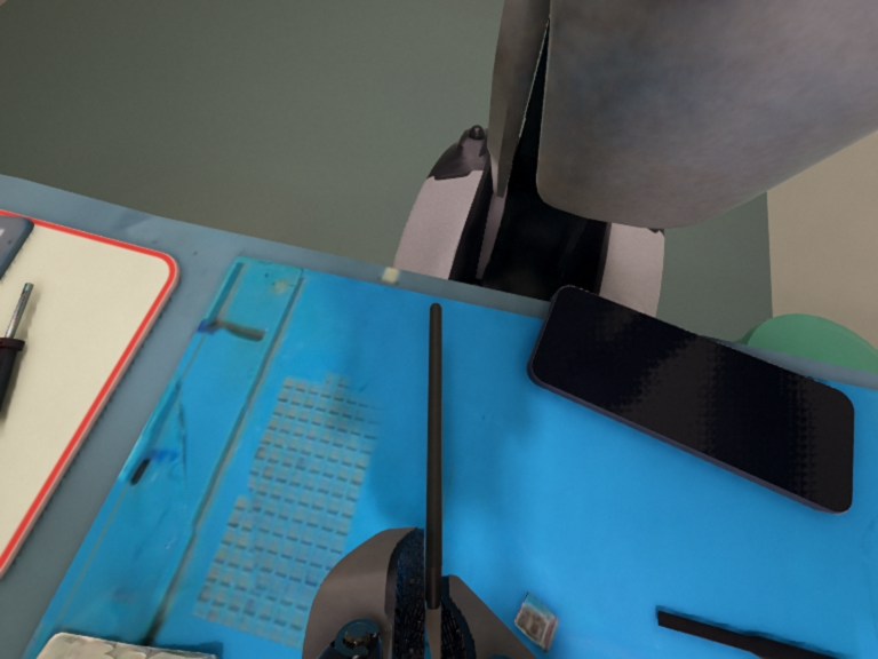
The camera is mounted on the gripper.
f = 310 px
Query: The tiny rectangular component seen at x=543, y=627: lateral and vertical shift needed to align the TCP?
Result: 5.2cm right, 4.3cm down.
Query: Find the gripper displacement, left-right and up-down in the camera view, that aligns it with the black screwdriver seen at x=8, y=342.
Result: 26.0cm left, 9.6cm up.
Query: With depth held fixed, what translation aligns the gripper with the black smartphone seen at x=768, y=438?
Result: 18.2cm right, 4.2cm up.
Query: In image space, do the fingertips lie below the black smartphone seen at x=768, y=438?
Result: Yes.
